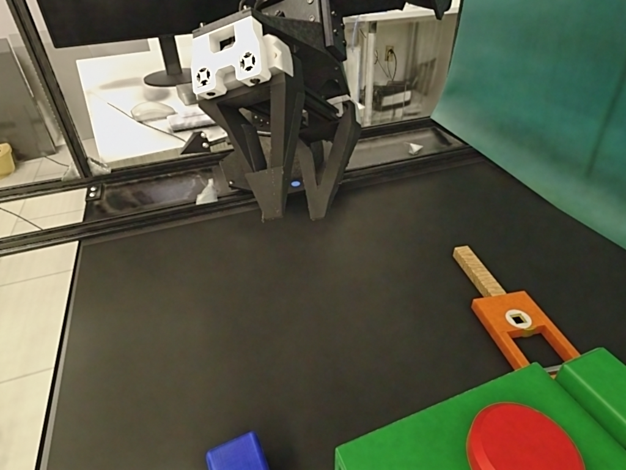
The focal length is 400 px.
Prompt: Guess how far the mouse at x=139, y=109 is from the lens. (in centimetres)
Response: About 98 centimetres.

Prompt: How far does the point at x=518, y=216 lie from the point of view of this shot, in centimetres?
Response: About 60 centimetres.

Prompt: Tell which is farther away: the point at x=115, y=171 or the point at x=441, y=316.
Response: The point at x=115, y=171.

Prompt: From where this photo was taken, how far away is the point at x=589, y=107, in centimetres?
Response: About 56 centimetres.

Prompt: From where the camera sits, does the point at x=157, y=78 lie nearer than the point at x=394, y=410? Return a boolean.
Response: False

